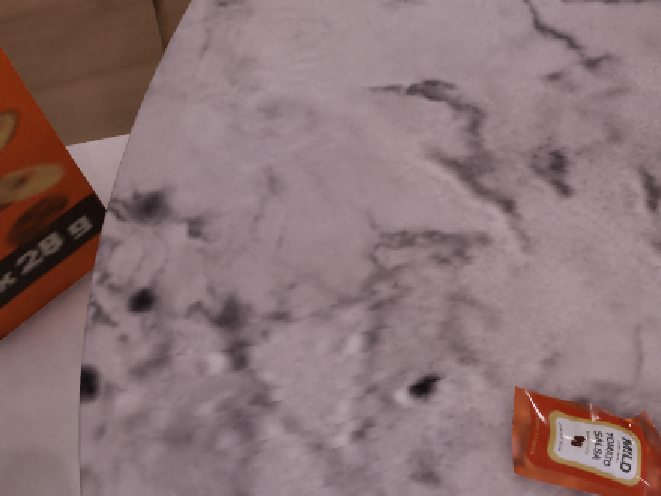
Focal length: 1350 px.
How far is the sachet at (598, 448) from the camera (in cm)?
58.6
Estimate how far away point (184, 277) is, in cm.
61.1
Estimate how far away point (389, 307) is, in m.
0.594
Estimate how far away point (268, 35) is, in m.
0.677
